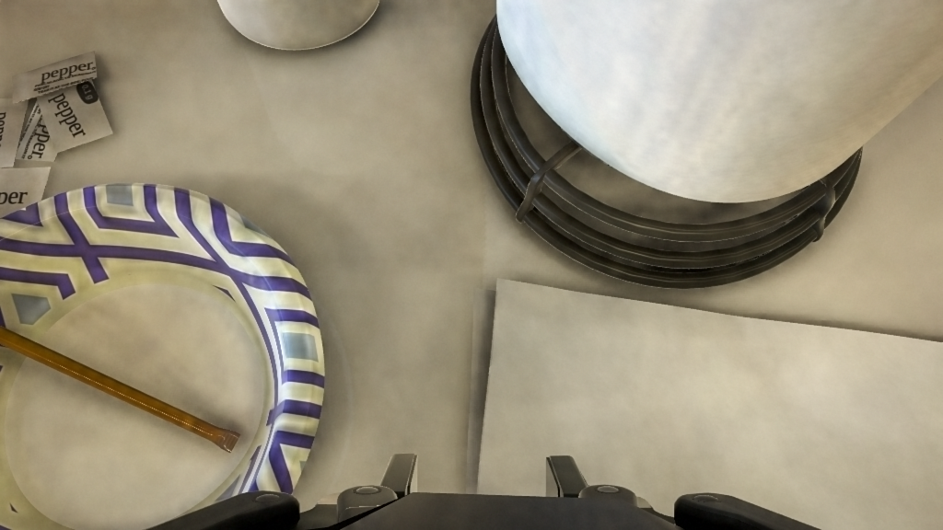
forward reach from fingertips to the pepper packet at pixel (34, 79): 0.108 metres
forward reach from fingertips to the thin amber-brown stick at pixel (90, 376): 0.050 metres
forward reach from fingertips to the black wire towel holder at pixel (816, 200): 0.065 metres
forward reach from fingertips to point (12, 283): 0.062 metres
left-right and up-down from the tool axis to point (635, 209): right 0.065 metres, up 0.090 metres
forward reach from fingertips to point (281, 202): 0.097 metres
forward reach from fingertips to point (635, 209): 0.097 metres
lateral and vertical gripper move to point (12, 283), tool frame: left 0.171 metres, up 0.058 metres
